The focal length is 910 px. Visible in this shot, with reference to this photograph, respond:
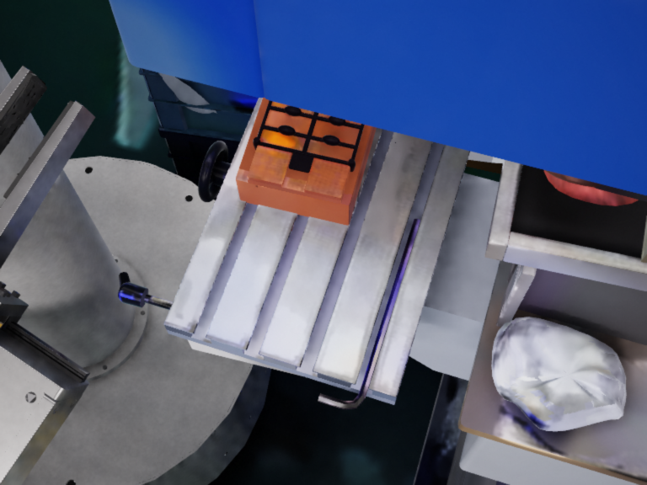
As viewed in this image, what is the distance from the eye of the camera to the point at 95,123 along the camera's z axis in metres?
1.726

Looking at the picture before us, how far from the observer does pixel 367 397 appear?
1507mm

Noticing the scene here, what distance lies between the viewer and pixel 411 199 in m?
0.585

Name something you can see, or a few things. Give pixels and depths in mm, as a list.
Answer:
- crumpled white rag (523, 363): 580 mm
- orange fixture (262, 183): 554 mm
- black round handwheel (211, 171): 658 mm

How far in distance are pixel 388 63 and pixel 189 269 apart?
30.9 cm

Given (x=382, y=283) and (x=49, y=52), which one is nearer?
(x=382, y=283)

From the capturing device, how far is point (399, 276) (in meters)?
0.568

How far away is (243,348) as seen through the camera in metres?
0.544

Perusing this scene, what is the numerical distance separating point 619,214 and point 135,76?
1384 mm

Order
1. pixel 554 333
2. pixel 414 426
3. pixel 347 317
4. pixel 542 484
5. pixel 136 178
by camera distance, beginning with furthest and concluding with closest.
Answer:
pixel 414 426, pixel 136 178, pixel 542 484, pixel 554 333, pixel 347 317

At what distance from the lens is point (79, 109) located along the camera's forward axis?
1.311 ft

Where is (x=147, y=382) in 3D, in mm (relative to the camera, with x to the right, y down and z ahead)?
(-239, 190, 1237)

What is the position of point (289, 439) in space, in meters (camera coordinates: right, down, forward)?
(-0.055, 0.319, 1.481)

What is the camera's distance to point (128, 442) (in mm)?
1205

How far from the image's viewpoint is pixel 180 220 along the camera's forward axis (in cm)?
133.5

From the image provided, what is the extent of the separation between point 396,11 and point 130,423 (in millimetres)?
1041

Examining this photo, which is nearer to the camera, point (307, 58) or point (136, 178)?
point (307, 58)

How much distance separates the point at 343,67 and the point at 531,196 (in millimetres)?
270
